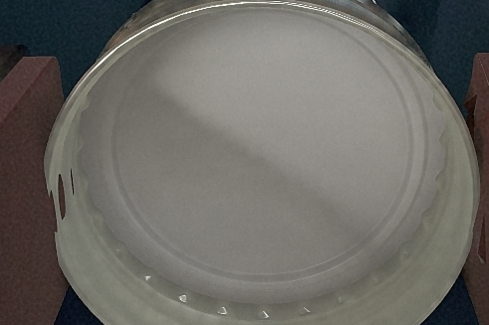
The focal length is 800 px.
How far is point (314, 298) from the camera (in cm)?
8.9
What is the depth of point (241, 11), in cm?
7.5
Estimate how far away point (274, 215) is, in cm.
8.5
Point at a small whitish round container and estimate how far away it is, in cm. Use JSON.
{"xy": [317, 203], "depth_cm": 8.5}
